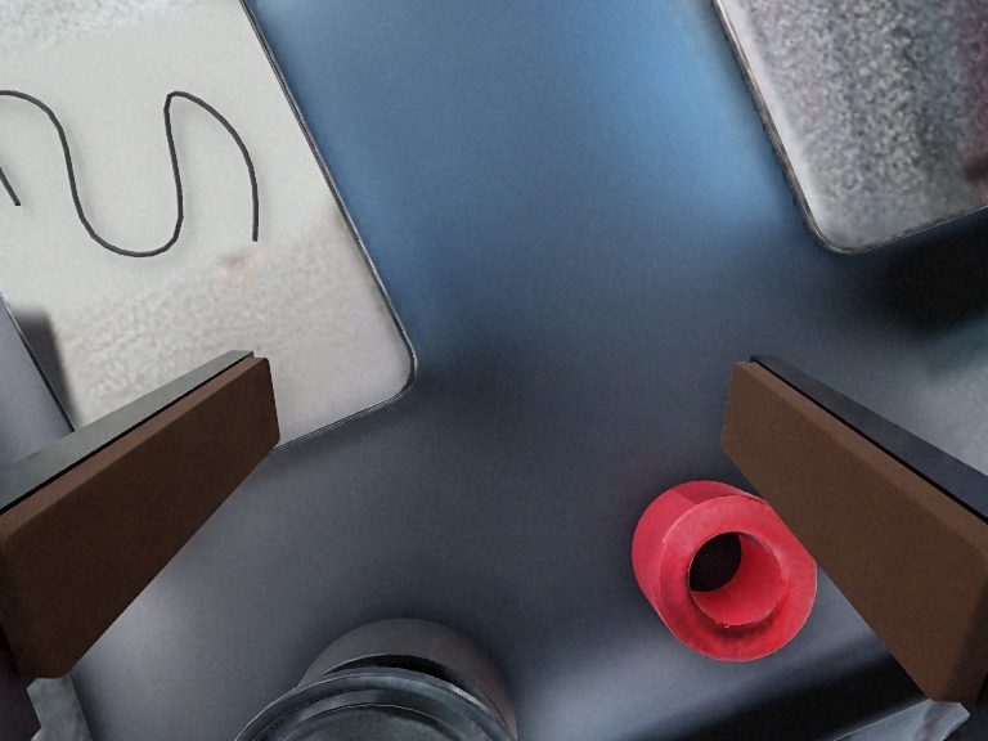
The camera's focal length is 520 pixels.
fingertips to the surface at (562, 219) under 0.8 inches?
nope
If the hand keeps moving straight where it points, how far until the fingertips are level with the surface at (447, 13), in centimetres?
about 5.4 centimetres
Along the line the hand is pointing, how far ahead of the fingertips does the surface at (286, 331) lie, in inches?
about 1.0 inches
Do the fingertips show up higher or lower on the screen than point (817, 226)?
lower
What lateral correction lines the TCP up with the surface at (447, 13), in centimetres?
1.2 centimetres to the left
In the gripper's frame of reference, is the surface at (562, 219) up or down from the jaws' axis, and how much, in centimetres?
2.7 centimetres up
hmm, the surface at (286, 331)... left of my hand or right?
left
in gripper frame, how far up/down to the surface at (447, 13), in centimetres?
6.9 centimetres up
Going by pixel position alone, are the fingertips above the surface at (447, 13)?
nope
